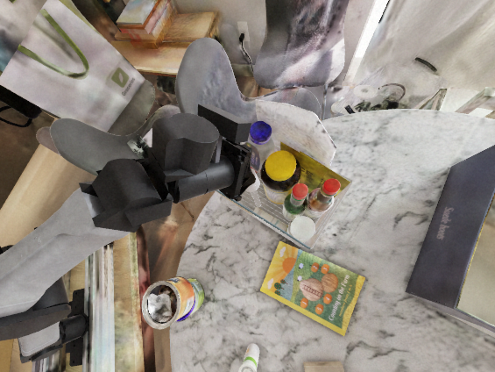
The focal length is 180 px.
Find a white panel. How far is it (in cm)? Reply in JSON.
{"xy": [310, 134], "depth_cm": 27.0}
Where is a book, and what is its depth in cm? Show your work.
Location: (302, 278)
Edges: (301, 313), (324, 259)
Span in the image = √((324 − 301)² + (313 − 259)²) = 59 px
Physical span ≈ 13.0 cm
Distance from the camera = focal length × physical span / span in the image = 180 × 13.0 / 59 = 39.7 cm
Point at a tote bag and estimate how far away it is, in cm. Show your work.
Location: (67, 81)
Edges: (24, 98), (84, 17)
Span in the image = √((84 − 24)² + (98 − 17)²) = 101 px
Physical span ≈ 46.5 cm
Distance from the camera = focal length × physical span / span in the image = 180 × 46.5 / 101 = 82.9 cm
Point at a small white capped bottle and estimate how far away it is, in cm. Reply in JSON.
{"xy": [253, 351], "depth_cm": 37.5}
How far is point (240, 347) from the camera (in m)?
0.41
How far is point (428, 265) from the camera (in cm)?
33.6
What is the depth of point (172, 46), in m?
1.18
